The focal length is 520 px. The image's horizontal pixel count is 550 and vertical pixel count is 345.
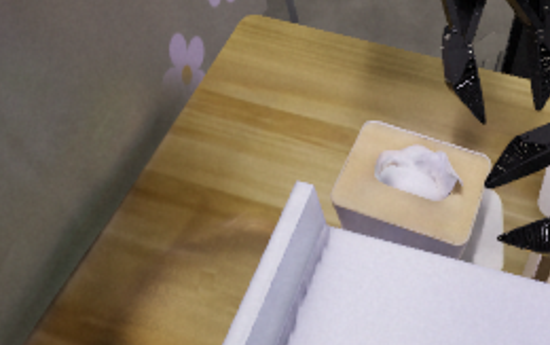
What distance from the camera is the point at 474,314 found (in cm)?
26.7

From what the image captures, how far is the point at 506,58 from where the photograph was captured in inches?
39.22

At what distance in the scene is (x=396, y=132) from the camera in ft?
1.726

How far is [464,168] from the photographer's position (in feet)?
1.611

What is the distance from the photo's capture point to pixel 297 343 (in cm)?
28.4

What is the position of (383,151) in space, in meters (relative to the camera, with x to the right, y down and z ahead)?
(0.114, -0.022, 0.519)

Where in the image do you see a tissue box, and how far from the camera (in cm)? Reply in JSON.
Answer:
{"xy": [430, 244], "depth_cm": 48.7}

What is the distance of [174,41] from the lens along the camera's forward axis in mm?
873

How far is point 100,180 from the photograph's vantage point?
864mm

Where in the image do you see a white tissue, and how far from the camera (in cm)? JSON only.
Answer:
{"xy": [441, 166], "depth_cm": 48.3}

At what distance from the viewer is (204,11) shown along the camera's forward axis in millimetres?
917
